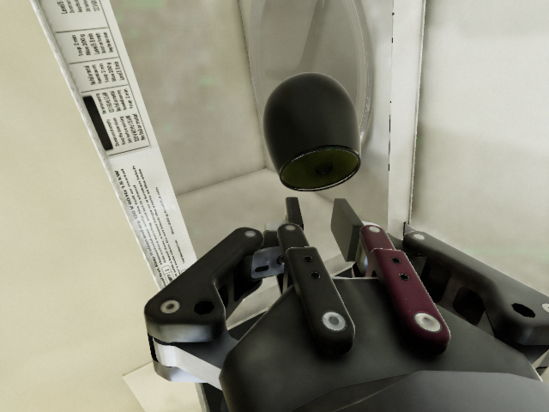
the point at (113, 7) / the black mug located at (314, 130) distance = 387 millimetres.
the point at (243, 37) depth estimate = 509 millimetres.
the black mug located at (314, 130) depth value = 260 millimetres.
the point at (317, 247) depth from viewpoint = 335 millimetres.
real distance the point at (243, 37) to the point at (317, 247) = 408 millimetres.
